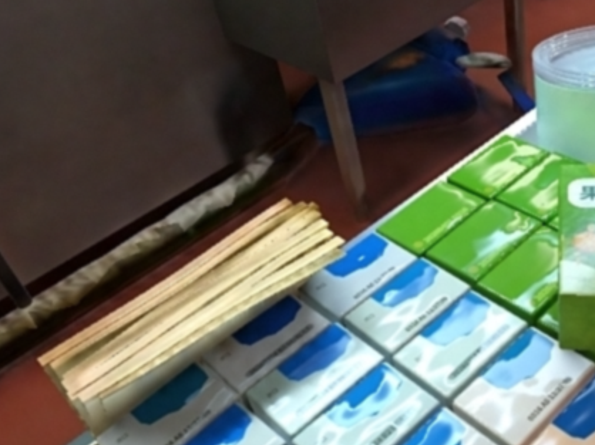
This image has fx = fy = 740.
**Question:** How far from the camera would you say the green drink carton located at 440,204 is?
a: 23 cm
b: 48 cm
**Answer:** b

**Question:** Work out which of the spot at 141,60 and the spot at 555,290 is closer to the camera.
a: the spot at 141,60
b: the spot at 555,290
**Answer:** b

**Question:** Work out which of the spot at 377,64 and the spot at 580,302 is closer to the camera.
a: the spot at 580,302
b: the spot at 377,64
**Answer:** a

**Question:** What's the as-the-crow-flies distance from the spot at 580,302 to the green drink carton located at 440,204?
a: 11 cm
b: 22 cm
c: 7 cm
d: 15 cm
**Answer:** d

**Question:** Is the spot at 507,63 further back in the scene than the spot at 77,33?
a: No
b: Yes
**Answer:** b

